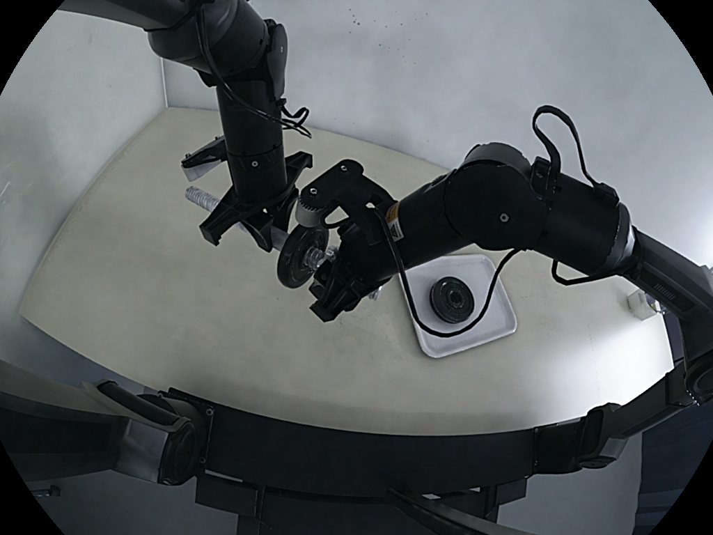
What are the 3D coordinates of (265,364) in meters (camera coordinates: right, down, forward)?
(-0.134, 0.143, 0.370)

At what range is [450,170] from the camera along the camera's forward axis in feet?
2.50

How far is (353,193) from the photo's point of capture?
22.7 centimetres

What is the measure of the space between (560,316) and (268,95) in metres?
0.81

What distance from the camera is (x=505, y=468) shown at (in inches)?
13.21

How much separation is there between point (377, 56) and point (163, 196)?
57.0cm

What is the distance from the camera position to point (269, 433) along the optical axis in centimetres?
29.6

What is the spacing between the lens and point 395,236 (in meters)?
0.21

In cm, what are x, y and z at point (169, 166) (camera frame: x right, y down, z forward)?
(-43.1, -23.2, 49.6)

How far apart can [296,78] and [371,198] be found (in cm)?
55.1

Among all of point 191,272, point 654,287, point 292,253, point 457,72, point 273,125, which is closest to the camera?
point 654,287

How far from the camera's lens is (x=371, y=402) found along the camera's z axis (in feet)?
1.26

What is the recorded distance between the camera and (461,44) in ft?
1.45

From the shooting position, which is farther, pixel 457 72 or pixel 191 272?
pixel 457 72

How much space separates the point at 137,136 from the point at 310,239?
2.201 feet

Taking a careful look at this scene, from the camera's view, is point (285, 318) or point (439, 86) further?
point (439, 86)

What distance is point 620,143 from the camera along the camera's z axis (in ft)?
1.67
